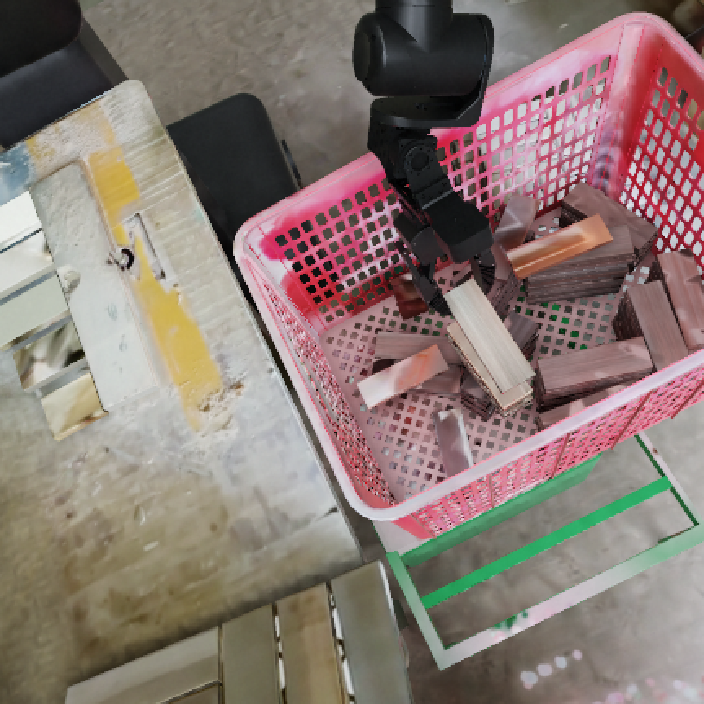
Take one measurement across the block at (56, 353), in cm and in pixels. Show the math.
Actual span ≈ 7.5 cm
Endpoints: (18, 375), (79, 340)
Apparent span = √((79 - 18)² + (375 - 340)²) = 70 px
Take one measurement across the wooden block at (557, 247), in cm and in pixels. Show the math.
Actual span ≈ 14.9 cm
Endpoints: (510, 267), (605, 227)
Apparent span = √((605 - 510)² + (267 - 227)²) = 103 px
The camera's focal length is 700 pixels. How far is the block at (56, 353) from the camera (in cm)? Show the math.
Distance from the camera = focal length × actual span / apparent span = 700 × 7.5 / 70 = 75.0 cm
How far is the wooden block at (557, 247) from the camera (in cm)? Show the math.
Distance from the camera = focal length × actual span / apparent span = 700 × 14.9 / 103 = 101.3 cm
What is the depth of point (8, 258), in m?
0.787
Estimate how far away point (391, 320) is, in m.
1.243
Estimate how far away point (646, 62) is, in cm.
92.6
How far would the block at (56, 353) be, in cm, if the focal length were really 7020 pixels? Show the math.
Distance from the camera = focal length × actual span / apparent span = 7020 × 7.5 / 70 = 752.1 cm
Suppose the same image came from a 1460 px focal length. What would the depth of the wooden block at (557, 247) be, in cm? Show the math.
Distance from the camera = focal length × actual span / apparent span = 1460 × 14.9 / 103 = 211.2 cm
